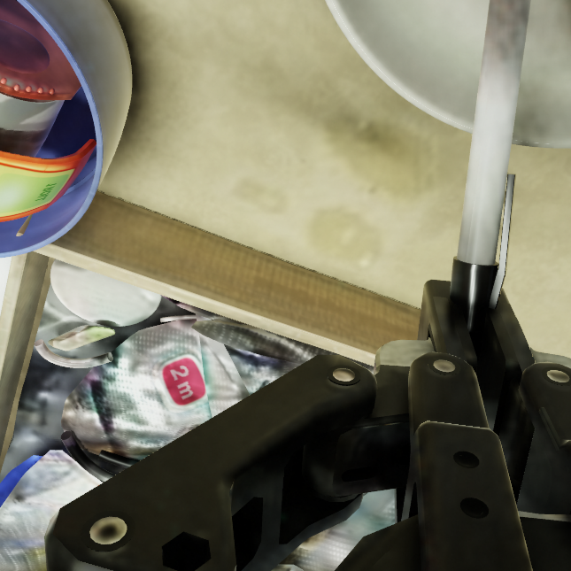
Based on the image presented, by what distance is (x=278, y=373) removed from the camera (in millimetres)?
260

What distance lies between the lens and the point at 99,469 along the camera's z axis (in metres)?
0.335

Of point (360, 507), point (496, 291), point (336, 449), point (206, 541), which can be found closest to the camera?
point (206, 541)

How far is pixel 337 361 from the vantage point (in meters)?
0.122

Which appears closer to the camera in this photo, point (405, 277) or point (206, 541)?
point (206, 541)

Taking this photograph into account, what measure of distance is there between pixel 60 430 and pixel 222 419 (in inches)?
10.53

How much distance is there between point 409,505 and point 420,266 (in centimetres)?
18.6

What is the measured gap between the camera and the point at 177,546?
0.283ft

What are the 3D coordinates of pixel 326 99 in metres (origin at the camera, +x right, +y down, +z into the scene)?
(0.014, -0.066, 0.236)

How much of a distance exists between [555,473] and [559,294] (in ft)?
0.640

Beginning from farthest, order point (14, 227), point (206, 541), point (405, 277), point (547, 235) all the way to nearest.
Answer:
1. point (405, 277)
2. point (547, 235)
3. point (14, 227)
4. point (206, 541)

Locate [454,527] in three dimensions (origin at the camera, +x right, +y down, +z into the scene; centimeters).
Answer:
(2.0, 2.9, 8.3)

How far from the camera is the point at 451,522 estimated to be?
0.274 ft

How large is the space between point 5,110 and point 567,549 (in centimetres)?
18.0

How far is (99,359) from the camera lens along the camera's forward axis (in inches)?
11.21

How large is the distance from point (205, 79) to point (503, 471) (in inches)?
7.16

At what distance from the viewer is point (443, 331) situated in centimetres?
13.8

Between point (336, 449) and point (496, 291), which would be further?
point (496, 291)

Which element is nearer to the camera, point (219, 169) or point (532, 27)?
point (532, 27)

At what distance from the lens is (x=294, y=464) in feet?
0.423

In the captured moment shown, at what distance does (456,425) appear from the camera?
101mm

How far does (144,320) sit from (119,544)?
0.695ft

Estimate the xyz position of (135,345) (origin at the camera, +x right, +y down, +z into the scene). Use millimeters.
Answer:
(-60, 24, 280)
